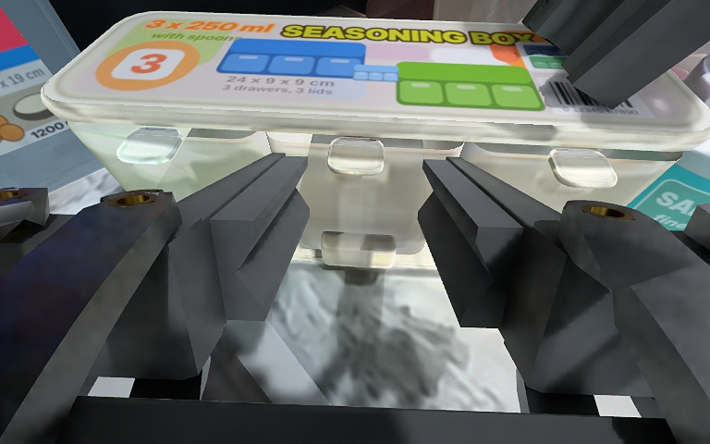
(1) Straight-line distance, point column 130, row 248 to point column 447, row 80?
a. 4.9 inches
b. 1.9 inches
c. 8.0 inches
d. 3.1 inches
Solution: a. 4.9 inches
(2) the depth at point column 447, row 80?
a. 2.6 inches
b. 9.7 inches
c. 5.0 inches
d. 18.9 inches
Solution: c. 5.0 inches
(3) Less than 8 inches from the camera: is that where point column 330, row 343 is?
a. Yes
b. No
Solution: a. Yes
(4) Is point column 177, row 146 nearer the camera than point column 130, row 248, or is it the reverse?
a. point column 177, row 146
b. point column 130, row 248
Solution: b. point column 130, row 248
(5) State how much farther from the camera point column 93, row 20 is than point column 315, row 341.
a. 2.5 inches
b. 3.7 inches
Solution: b. 3.7 inches
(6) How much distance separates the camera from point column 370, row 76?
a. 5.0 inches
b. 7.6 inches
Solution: a. 5.0 inches
